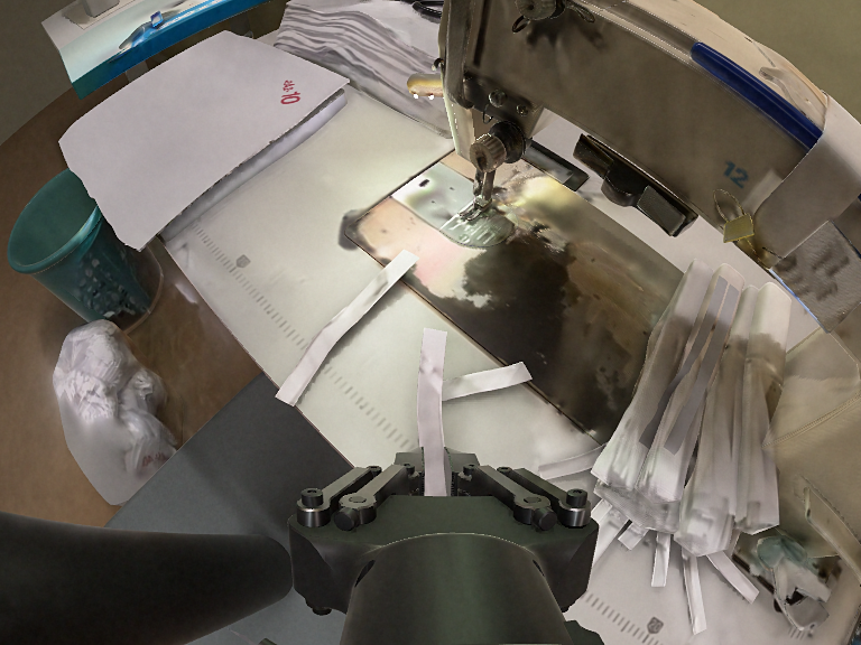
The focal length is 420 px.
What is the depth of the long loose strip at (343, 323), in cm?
29.8
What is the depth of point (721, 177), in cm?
13.5
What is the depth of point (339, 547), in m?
0.098
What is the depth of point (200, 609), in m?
0.297
